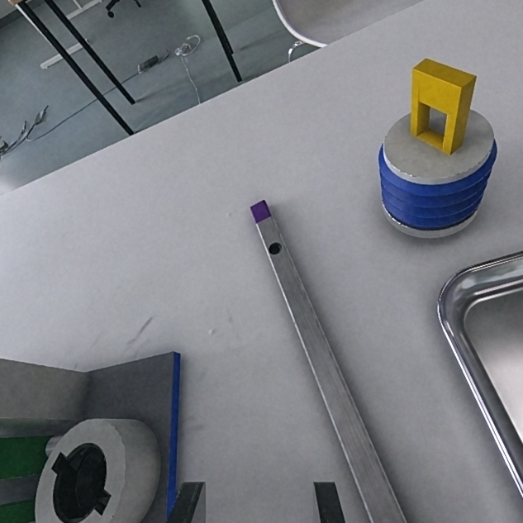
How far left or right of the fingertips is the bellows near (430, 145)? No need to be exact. right 8cm
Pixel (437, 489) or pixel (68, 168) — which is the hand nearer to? pixel (437, 489)
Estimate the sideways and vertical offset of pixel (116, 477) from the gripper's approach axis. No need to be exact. left 8cm, down 3cm
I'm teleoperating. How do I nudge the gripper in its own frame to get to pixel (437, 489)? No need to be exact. right 8cm, down 3cm, forward 5cm
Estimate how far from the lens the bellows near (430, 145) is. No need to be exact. about 16cm
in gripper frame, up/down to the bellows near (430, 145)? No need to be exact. up 14cm
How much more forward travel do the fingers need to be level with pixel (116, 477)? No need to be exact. about 6cm
